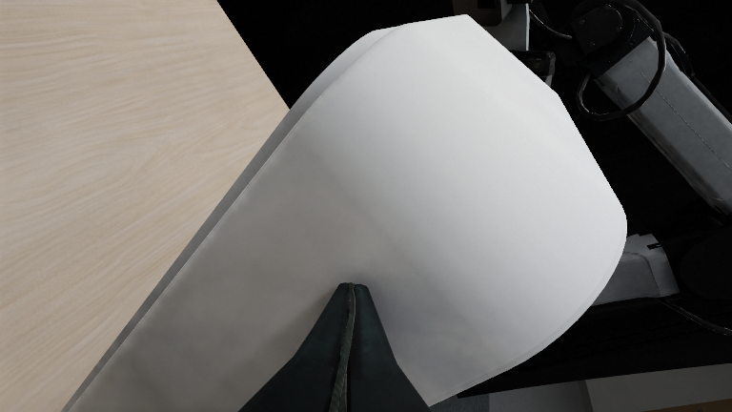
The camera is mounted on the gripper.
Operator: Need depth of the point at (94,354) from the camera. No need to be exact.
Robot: ~27 cm.
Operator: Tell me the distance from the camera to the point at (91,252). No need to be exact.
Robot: ~30 cm.
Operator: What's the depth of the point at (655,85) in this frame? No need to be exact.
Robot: ~30 cm.
